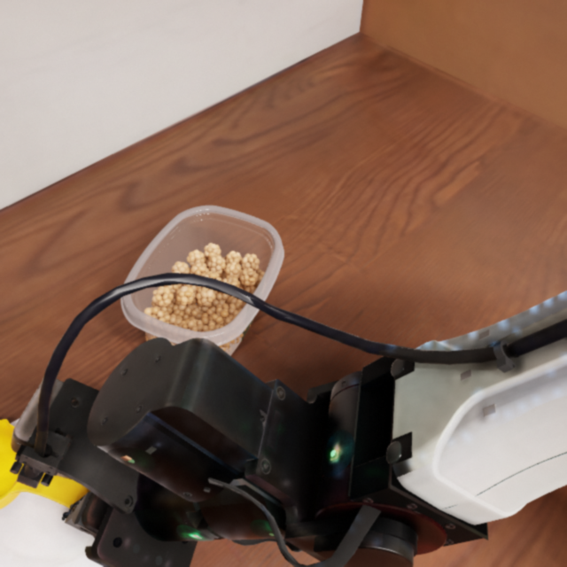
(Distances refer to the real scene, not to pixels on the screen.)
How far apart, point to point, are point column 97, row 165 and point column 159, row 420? 57.3 centimetres
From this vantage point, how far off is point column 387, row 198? 75.5 centimetres
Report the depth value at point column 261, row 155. 79.5 centimetres
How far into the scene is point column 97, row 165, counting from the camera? 76.1 centimetres
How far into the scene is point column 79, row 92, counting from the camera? 68.8 centimetres
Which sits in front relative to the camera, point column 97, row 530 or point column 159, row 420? point column 159, row 420
